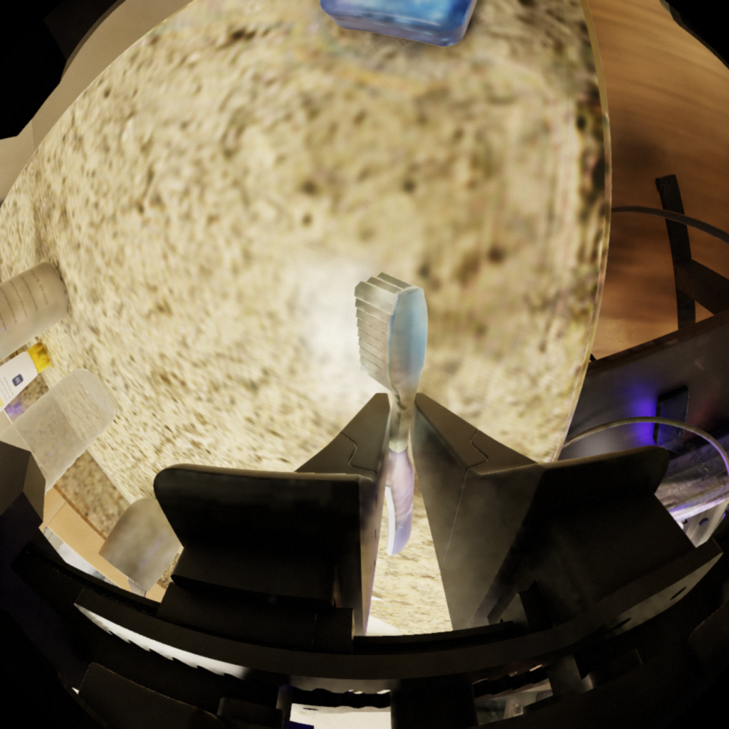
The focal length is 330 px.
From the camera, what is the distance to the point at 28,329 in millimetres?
144

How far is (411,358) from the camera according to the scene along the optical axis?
0.08m

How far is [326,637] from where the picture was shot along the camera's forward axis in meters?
0.03

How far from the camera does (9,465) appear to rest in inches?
1.04

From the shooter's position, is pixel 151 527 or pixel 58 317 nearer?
pixel 58 317

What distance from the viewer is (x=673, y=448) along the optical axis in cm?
21.8

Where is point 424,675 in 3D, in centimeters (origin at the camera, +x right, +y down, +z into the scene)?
(0.6, 3.1, 2.2)

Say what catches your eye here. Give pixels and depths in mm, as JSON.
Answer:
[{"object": "grey metal cup", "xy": [142, 557], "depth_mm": 265}, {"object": "clear bottle", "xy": [60, 412], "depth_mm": 174}]

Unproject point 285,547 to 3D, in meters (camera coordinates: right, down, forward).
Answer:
(-0.011, 0.025, 0.039)

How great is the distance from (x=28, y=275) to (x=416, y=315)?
0.27 metres

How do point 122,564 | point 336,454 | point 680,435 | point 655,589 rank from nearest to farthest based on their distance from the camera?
point 655,589
point 336,454
point 680,435
point 122,564

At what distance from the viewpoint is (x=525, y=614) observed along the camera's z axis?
1.28 inches

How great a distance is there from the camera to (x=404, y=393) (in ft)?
0.27

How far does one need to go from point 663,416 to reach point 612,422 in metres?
0.07

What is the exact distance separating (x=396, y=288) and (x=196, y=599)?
0.07 metres

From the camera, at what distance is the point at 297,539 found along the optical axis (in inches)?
1.51

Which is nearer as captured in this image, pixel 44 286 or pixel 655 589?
pixel 655 589

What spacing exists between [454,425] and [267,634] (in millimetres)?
62
